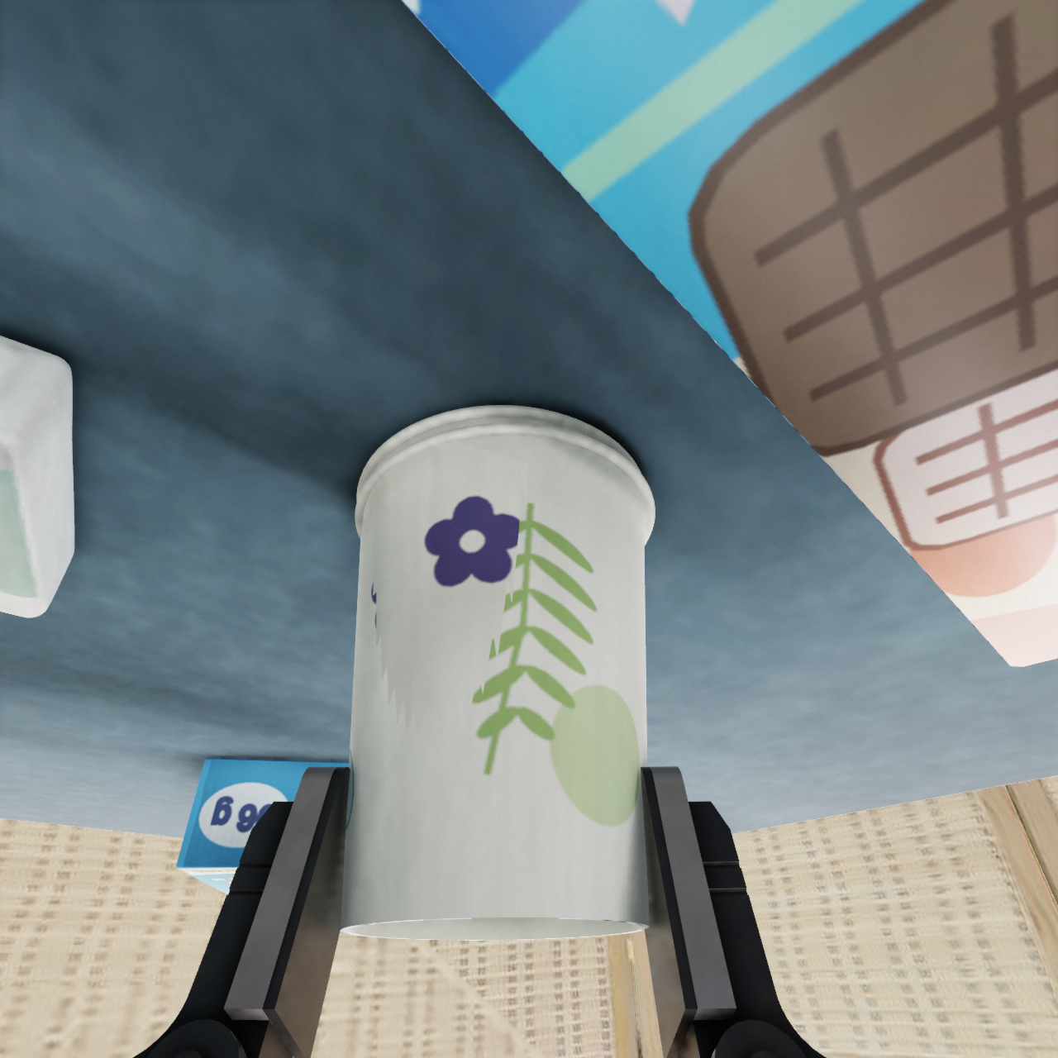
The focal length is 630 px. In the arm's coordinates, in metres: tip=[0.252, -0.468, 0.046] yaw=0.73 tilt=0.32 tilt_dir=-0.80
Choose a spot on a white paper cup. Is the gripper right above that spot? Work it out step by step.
White paper cup: at (429, 548)
Going straight down, the gripper lands at: (499, 499)
Offset right in the image: about -0.011 m
Offset up in the image: about 0.025 m (measured in the arm's xy plane; from this camera angle, the point appears below the landing spot)
Image right, in the arm's axes = (cos(yaw), sin(yaw)) = (cos(0.73), sin(0.73)) = (0.745, 0.667)
Image up, in the arm's axes = (-sin(yaw), cos(yaw)) = (-0.667, 0.745)
Move = offset right * image right + offset up * image up = -0.011 * (0.745, 0.667) + 0.025 * (-0.667, 0.745) = (-0.025, 0.011) m
Goal = tip + move = (0.252, -0.468) + (-0.025, 0.011) = (0.227, -0.457) m
Distance to move = sqrt((-0.025)^2 + 0.011^2) = 0.027 m
Lined up (within 0.02 m)? 0.027 >= 0.02, so no
